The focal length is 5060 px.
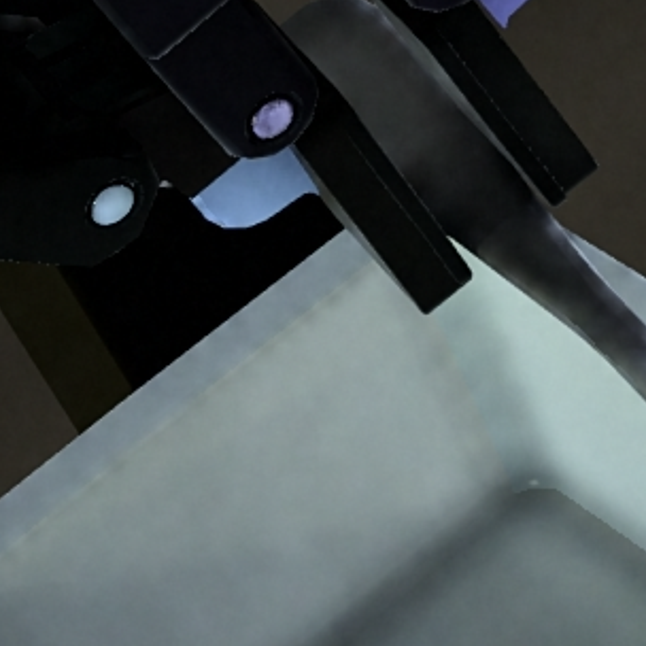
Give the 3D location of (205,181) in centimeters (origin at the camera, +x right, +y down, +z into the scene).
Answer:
(-1.2, -1.5, 52.4)

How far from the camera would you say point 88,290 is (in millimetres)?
1144

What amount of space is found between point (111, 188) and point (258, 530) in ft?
0.525

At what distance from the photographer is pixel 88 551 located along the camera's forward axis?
2.140 ft

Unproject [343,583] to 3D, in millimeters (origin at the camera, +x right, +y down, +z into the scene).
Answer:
(3, 35, 672)

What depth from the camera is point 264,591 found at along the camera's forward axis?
667 millimetres

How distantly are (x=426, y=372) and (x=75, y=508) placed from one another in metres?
0.052

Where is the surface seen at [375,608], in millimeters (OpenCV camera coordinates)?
(7, 38, 673)

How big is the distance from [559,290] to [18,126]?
62mm

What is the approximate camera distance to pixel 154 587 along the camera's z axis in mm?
658

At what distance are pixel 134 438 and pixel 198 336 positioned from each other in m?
0.512

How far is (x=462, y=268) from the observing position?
54.8 cm

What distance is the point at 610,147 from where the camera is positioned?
2014mm

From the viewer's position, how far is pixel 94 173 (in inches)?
19.96

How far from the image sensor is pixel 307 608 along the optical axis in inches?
26.39

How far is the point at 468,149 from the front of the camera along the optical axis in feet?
1.829
